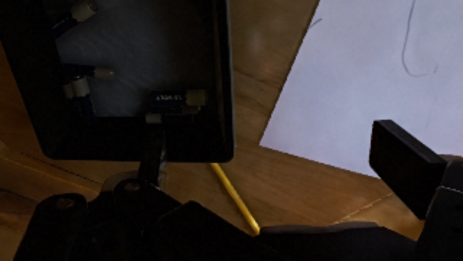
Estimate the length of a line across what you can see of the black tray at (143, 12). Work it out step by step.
Actual size ≈ 16.9 cm
Edges: (8, 63), (231, 50)
Size in pixels = √((231 - 8)² + (63 - 50)²) = 223 px
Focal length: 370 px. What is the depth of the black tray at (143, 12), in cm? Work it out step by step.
Distance from the camera = focal length · actual size / size in pixels = 370 · 16.9 / 223 = 28.0 cm
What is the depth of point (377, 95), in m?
0.306
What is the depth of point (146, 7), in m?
0.295
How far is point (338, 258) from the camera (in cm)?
8.2
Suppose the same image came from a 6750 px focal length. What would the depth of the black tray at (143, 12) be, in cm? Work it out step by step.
Distance from the camera = focal length · actual size / size in pixels = 6750 · 16.9 / 223 = 511.5 cm
